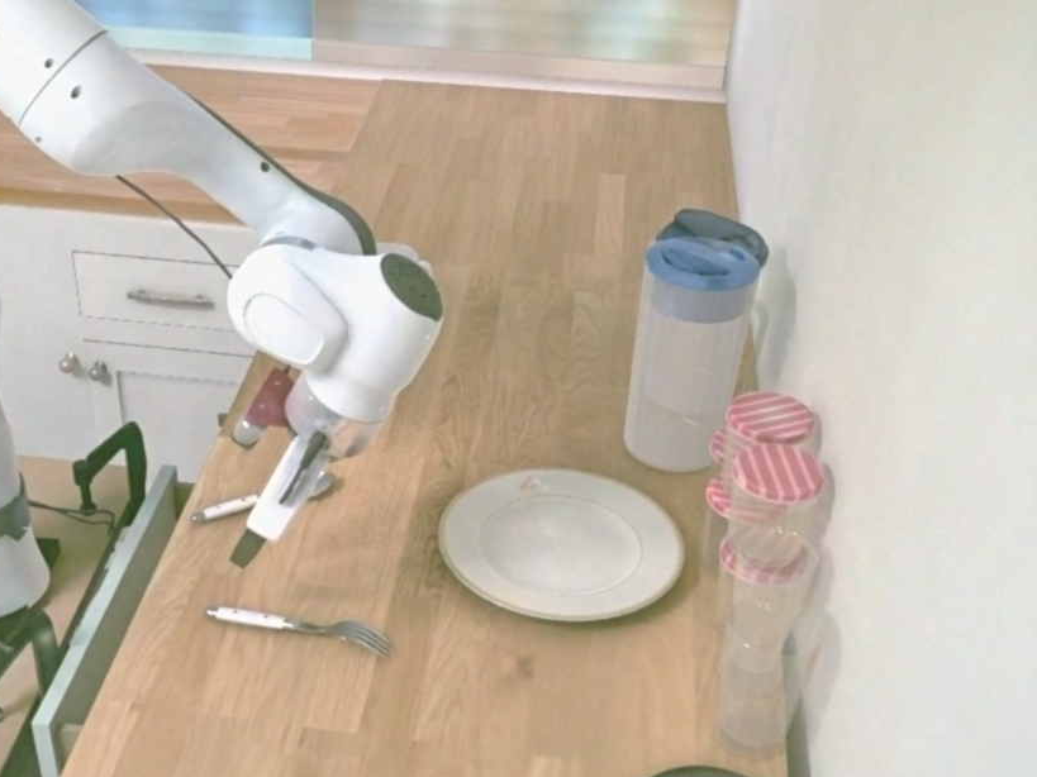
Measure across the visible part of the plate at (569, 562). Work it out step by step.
Physical size ≈ 25.8 cm
Edges: (438, 531), (684, 556)
Size in the image = sqrt((684 - 438)^2 + (556 - 531)^2) = 247 px
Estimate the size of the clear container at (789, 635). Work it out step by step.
Physical size ≈ 14.9 cm
Edges: (745, 756), (782, 596)
Size in the image = sqrt((782 - 745)^2 + (756 - 596)^2) = 164 px
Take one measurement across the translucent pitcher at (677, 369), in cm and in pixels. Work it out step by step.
Physical size ≈ 13.3 cm
Edges: (633, 364), (753, 379)
Size in the image = sqrt((753 - 633)^2 + (379 - 364)^2) = 121 px
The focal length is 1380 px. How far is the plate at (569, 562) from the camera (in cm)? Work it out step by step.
Distance from the camera = focal length * physical size / size in the image = 1380 * 25.8 / 247 = 144.1 cm
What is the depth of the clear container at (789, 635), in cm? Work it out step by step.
Distance from the camera = focal length * physical size / size in the image = 1380 * 14.9 / 164 = 125.4 cm
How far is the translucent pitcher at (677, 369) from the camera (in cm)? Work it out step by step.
Distance from the camera = focal length * physical size / size in the image = 1380 * 13.3 / 121 = 151.7 cm
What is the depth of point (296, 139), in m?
2.388
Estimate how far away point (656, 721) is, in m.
1.272
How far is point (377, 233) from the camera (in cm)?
208.9
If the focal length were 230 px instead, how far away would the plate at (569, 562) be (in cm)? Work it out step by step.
Distance from the camera = focal length * physical size / size in the image = 230 * 25.8 / 247 = 24.0 cm
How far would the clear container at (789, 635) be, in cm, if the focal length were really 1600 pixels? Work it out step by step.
Distance from the camera = focal length * physical size / size in the image = 1600 * 14.9 / 164 = 145.4 cm
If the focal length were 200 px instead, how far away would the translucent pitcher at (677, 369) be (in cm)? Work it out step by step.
Distance from the camera = focal length * physical size / size in the image = 200 * 13.3 / 121 = 22.0 cm
